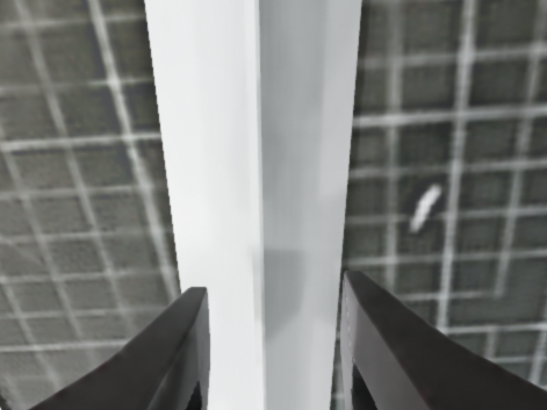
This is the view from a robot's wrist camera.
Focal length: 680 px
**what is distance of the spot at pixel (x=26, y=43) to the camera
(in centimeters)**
9.5

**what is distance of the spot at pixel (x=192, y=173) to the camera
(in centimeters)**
10.6

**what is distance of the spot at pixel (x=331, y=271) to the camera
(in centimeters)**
12.1

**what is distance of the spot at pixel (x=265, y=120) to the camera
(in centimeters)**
10.0

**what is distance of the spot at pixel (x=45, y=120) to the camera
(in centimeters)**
10.4

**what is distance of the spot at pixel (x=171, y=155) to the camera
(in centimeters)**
10.4

